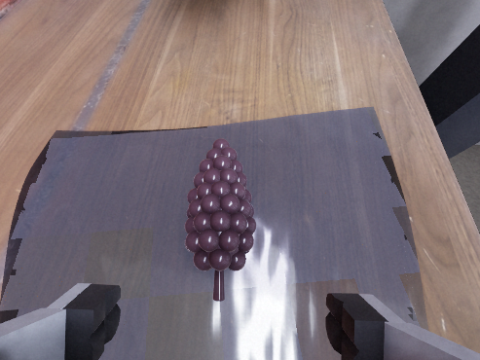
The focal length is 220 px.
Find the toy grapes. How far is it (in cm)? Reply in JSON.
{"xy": [228, 224], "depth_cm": 17.0}
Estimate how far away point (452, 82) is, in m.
0.51
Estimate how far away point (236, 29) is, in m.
0.40
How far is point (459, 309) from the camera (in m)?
0.19
